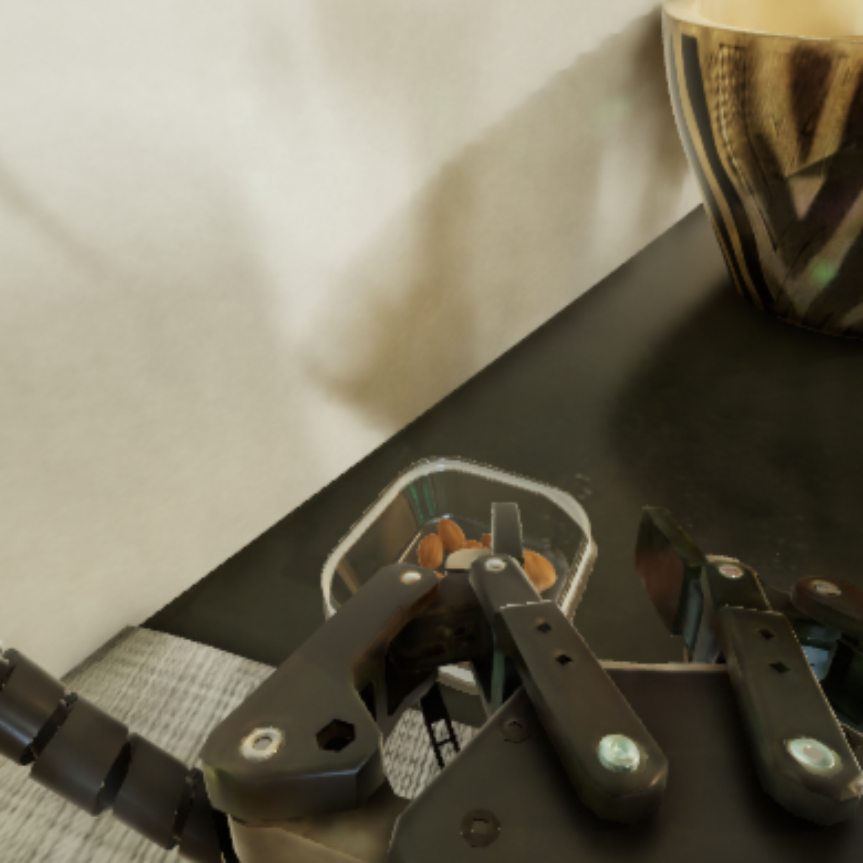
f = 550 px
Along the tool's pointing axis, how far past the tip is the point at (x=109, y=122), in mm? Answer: 24 millimetres
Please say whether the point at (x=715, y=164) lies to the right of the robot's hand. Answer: yes
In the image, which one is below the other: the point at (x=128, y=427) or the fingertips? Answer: the fingertips
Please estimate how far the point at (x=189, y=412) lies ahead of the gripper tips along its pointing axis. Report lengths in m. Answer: 0.046 metres
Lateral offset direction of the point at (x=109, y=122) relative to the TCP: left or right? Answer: left
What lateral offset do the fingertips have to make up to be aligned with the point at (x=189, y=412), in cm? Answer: left 13.6 centimetres
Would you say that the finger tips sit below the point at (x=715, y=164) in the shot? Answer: yes
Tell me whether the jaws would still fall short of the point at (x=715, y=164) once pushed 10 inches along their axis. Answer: no
